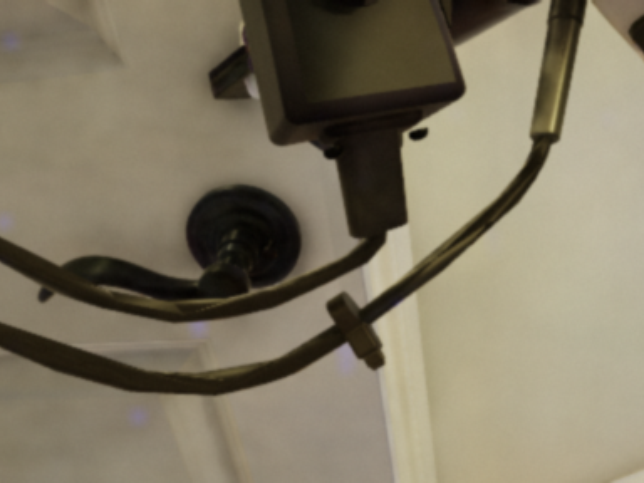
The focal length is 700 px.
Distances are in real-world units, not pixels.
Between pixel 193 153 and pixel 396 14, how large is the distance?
0.791 ft

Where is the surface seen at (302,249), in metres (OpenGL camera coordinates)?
(-0.011, -0.004, -0.390)

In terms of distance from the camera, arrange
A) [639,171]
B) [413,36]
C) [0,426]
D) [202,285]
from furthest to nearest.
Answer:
[639,171], [0,426], [202,285], [413,36]

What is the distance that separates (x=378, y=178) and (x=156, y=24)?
0.740ft

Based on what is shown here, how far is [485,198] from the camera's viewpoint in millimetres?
796

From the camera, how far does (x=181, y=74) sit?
34.5cm

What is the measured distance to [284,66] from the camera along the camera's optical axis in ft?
0.44

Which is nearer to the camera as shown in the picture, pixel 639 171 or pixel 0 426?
pixel 0 426

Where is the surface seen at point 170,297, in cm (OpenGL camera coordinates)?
(-7.6, -2.8, -34.9)

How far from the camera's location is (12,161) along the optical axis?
1.263 ft

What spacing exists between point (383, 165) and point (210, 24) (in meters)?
0.21

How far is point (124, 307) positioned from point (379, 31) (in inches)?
3.57

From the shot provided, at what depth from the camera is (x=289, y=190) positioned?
14.62 inches

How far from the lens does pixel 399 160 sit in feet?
0.49

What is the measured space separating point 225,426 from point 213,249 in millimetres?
159

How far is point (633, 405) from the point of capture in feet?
3.42

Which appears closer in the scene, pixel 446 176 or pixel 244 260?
pixel 244 260

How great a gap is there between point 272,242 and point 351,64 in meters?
0.24

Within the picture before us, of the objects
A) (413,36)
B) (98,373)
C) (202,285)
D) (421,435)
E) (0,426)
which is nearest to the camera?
(413,36)

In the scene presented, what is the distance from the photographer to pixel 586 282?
901 mm

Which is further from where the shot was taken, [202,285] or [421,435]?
[421,435]

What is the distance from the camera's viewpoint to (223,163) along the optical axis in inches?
14.49

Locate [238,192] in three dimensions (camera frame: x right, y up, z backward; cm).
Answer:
(-4.4, 2.6, -36.9)
